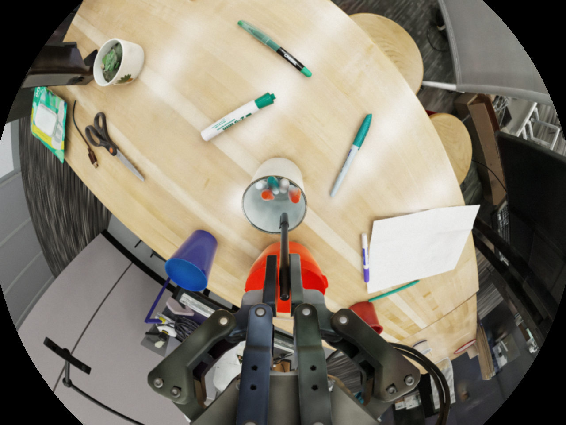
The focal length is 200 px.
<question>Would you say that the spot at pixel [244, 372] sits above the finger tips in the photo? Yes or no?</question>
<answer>No</answer>
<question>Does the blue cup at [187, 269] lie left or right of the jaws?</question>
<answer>Left</answer>
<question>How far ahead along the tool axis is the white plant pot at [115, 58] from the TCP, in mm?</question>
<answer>About 179 mm</answer>
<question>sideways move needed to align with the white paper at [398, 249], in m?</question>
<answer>0.243 m right</answer>
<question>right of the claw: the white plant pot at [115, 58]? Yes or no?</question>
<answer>No</answer>
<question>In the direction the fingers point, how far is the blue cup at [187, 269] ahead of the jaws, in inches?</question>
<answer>About 5.1 in</answer>
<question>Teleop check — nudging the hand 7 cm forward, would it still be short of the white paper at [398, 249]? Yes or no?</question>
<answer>Yes</answer>
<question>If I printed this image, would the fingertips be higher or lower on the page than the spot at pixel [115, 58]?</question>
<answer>Lower</answer>
